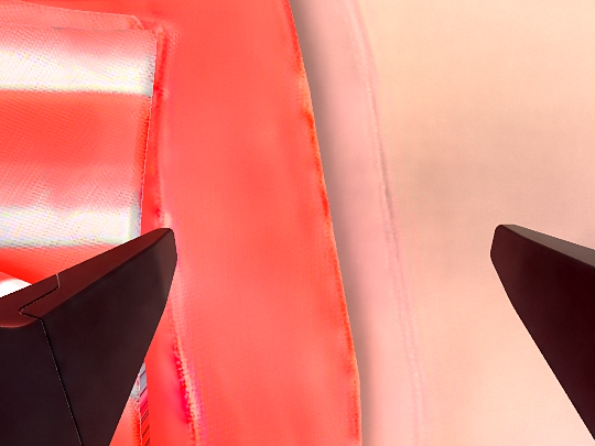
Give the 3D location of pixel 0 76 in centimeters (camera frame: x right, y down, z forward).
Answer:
(-13.9, -6.9, 18.4)

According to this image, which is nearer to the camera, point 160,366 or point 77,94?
point 77,94

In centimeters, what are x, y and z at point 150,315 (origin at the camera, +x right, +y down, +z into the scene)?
(-3.4, 2.1, 9.4)

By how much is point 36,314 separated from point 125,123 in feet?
0.487

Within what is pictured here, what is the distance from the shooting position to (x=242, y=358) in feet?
0.686

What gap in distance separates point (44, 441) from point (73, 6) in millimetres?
215

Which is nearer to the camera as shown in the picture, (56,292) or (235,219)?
(56,292)

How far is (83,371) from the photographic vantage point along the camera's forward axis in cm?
7.0

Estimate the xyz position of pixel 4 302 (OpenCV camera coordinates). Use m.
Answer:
(-0.047, 0.013, 0.065)

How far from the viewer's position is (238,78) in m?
0.199

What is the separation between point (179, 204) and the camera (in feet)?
0.662

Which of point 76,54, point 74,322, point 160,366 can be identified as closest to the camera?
point 74,322

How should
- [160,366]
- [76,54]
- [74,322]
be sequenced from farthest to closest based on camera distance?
[160,366] → [76,54] → [74,322]

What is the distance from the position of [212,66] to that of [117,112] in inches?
2.01

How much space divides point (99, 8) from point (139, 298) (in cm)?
18.2

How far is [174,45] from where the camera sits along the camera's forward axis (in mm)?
198

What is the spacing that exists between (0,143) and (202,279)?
4.51 inches

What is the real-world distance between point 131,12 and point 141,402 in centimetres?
19.7

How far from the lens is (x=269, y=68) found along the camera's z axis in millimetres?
199

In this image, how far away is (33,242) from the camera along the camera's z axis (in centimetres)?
18.9

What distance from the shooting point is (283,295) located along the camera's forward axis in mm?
207

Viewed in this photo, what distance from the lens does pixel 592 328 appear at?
0.080 meters

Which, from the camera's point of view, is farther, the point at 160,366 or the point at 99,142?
the point at 160,366
